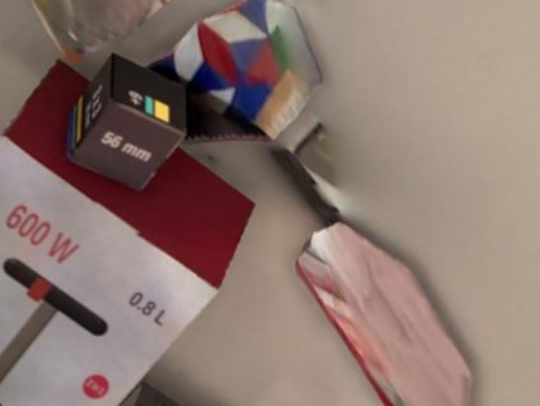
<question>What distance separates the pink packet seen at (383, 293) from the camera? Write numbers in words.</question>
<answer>One hundred fifteen centimetres</answer>
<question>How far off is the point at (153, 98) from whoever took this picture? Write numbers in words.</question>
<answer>One hundred three centimetres</answer>
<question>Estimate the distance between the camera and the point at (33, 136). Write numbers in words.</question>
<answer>One hundred three centimetres</answer>
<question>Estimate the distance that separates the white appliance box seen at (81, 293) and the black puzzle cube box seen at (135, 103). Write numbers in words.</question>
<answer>Fifteen centimetres</answer>
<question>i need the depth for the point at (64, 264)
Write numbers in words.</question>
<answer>One hundred six centimetres</answer>
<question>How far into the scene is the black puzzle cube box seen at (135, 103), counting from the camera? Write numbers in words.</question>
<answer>One hundred two centimetres</answer>
